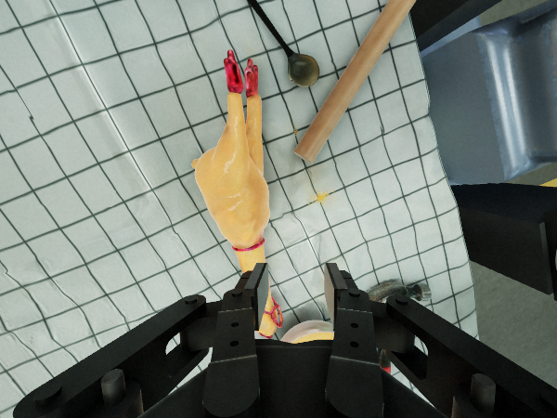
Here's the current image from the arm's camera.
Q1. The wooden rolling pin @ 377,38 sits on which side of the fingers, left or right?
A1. Right.

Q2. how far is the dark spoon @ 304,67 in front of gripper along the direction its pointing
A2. 17.0 cm.

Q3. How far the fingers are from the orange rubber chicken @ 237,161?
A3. 13.0 cm.

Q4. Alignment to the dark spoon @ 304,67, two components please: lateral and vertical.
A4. Right: 0.7 cm, up: 18.7 cm.

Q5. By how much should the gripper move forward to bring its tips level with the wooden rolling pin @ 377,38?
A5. 16.3 cm.

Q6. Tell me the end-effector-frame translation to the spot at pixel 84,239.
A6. Left: 24.6 cm, down: 1.2 cm, forward: 12.8 cm.

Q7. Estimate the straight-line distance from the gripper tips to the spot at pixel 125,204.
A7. 24.2 cm.

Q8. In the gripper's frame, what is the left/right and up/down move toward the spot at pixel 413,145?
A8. Right: 15.4 cm, up: 10.0 cm.

